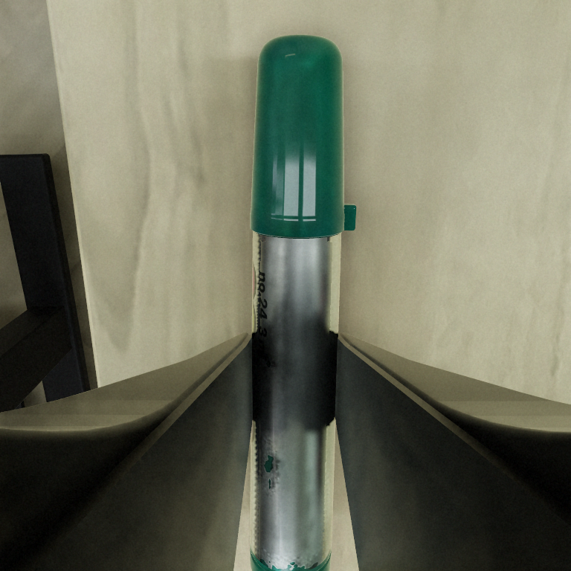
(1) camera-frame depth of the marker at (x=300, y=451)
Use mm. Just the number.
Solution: 96
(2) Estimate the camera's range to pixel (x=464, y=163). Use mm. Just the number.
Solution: 108
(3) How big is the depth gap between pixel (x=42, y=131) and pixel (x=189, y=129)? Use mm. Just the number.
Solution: 660
